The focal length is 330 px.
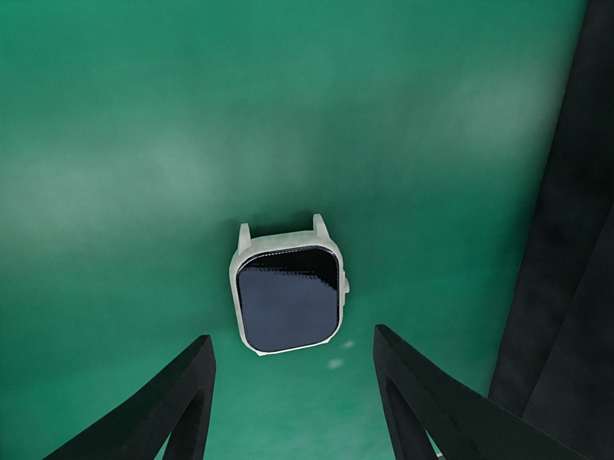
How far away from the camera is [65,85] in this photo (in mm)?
84

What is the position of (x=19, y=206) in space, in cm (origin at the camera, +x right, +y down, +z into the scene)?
(-8.3, -0.7, 9.4)

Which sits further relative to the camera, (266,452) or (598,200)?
(266,452)

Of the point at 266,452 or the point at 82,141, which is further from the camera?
the point at 266,452

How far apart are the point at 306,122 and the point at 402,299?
87 millimetres

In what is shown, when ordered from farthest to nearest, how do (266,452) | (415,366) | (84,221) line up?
(266,452), (84,221), (415,366)

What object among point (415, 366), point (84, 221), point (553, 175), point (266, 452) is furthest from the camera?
point (266, 452)

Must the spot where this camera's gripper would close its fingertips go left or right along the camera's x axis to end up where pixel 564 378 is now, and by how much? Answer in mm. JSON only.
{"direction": "right", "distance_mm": 92}

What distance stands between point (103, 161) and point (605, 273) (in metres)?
0.15

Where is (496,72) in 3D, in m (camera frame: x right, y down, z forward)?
(0.062, -0.051, 0.106)

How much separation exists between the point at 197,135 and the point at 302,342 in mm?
81

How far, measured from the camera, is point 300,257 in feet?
0.35

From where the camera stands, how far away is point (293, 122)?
0.328 feet

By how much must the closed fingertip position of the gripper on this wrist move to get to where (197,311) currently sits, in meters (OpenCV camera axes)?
(-0.037, -0.006, 0.018)

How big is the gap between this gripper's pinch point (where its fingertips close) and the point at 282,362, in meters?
0.04

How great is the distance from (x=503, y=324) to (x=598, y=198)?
80mm

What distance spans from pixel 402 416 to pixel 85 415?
12.7cm

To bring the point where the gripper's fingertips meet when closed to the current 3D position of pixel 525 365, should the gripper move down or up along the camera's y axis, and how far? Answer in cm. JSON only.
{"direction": "down", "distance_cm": 2.8}

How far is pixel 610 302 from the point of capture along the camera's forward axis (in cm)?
9.4

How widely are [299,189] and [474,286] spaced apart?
96mm

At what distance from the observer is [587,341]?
10.2 cm

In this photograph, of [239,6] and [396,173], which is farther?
[396,173]

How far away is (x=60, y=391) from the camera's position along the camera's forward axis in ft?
0.41

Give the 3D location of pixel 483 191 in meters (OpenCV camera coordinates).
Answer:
(0.068, -0.015, 0.126)

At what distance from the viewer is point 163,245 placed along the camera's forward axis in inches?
4.26

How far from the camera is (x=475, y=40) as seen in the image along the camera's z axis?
0.330 ft

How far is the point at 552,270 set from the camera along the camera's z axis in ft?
0.43
